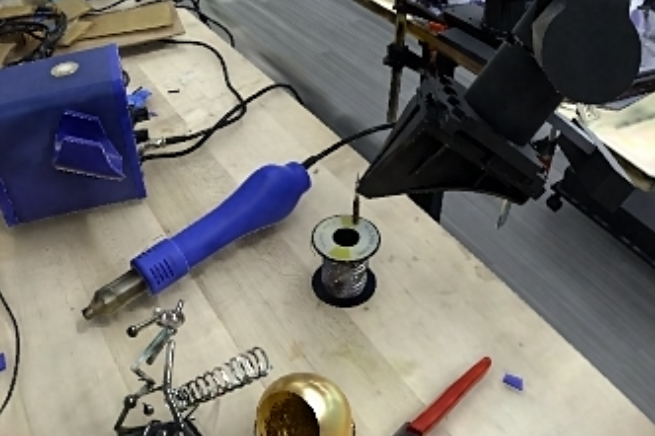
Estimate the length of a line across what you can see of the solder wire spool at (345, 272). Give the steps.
Real size ~ 7.7 cm
Endpoints: (345, 215), (345, 307)
Size in pixels = 307 - 215 = 92 px
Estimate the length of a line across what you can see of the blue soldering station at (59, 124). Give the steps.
Real size ~ 15.5 cm
Endpoints: (45, 59), (78, 210)
Size in pixels = sqrt((78 - 45)**2 + (210 - 59)**2) = 155 px
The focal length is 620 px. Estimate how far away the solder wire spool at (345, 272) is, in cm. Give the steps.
Depth = focal length * real size / size in pixels = 620 * 7.7 / 92 = 51.9 cm
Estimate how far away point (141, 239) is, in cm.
58.0
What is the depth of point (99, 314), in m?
0.49
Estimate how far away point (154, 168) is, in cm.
66.8
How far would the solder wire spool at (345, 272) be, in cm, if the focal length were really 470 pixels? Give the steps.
Depth = focal length * real size / size in pixels = 470 * 7.7 / 92 = 39.3 cm
